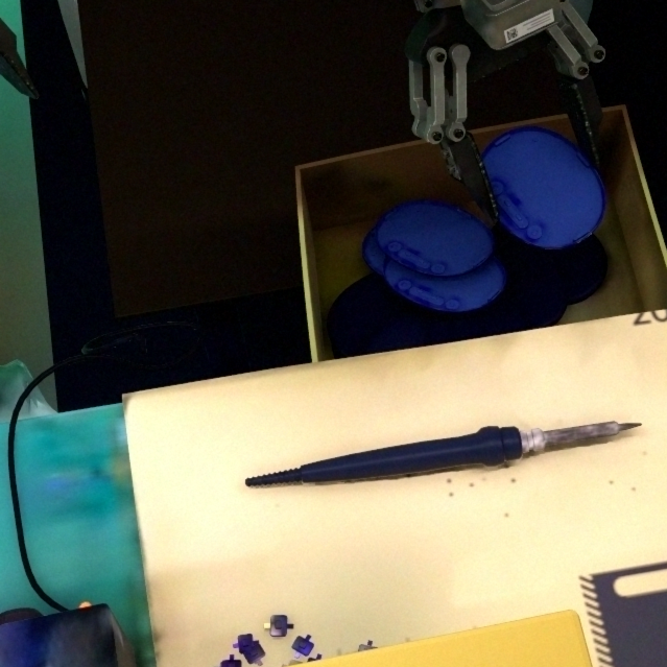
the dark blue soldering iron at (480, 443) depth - 0.896 meters.
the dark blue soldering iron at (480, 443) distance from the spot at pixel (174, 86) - 0.597 meters.
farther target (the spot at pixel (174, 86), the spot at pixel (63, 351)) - The spot at pixel (63, 351).
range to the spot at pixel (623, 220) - 1.090 meters.
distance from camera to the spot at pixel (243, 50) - 1.398 meters.
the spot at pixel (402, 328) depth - 1.046 meters.
